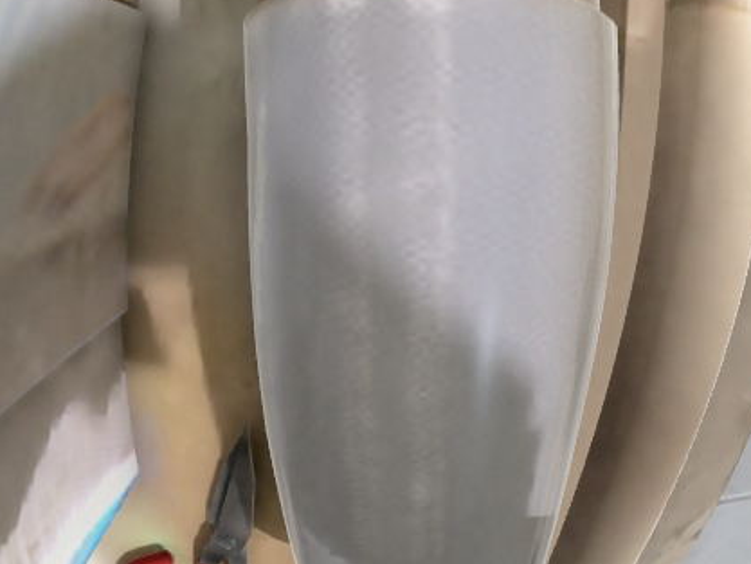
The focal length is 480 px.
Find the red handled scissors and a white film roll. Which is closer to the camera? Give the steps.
Red handled scissors: pixel (231, 521), depth ~ 17.3 cm
White film roll: pixel (458, 186), depth ~ 6.3 cm
Depths: 6.3 < 17.3
Answer: white film roll
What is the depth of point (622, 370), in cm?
11.5
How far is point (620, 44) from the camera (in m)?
0.127
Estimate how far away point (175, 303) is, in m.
0.152
